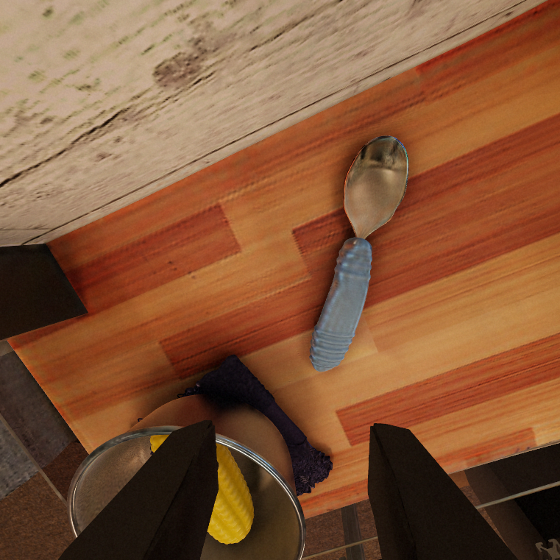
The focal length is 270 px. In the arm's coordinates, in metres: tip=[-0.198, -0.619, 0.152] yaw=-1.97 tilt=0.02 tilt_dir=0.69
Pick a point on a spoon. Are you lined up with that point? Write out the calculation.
Spoon: pixel (332, 333)
Spot straight below the gripper: (301, 335)
Error right in the picture ≈ 0.018 m
Error up in the picture ≈ 0.007 m
Picture right, in the arm's axes = (cos(yaw), sin(yaw)) = (cos(-1.97), sin(-1.97)) = (-0.389, -0.921)
Picture up, in the arm's axes = (-sin(yaw), cos(yaw)) = (0.921, -0.389)
Move = error right * picture right + error up * picture up = 0.018 * (-0.389, -0.921) + 0.007 * (0.921, -0.389) = (-0.001, -0.019) m
Goal = tip + move = (-0.198, -0.619) + (-0.001, -0.019) = (-0.199, -0.638) m
Length of the move = sqrt((-0.001)^2 + (-0.019)^2) = 0.019 m
Lined up (within 0.02 m)? 0.019 < 0.02, so yes
